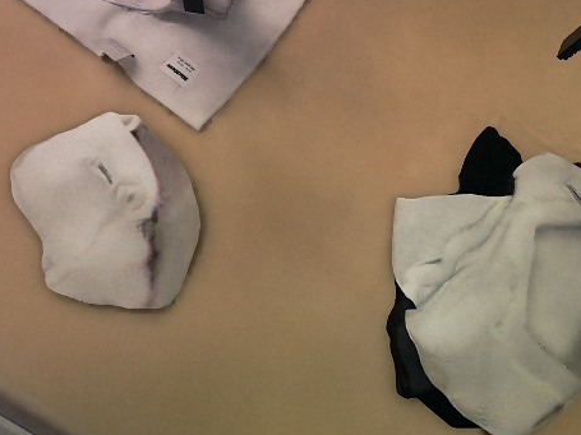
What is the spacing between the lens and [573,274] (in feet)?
1.62

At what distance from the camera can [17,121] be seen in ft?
1.53

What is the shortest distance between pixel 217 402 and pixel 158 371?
0.07 m

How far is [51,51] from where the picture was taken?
48.6cm

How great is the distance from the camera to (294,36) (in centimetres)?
55.1

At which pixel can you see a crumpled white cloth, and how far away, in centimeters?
[536,268], 48.1 centimeters

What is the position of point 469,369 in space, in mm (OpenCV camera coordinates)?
(194, 165, 455)

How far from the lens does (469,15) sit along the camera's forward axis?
24.10 inches

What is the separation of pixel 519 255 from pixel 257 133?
1.086 feet

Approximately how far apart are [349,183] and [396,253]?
0.11 metres

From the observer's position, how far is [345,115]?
0.55m

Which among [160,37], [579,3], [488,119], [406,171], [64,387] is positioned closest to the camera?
[64,387]

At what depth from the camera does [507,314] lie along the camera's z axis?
0.45 metres

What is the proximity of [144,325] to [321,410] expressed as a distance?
227 mm

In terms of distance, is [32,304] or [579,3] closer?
[32,304]

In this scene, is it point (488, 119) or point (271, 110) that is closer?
point (271, 110)

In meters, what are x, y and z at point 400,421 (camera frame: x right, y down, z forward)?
(0.133, 0.248, 0.507)

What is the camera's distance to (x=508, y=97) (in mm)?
606
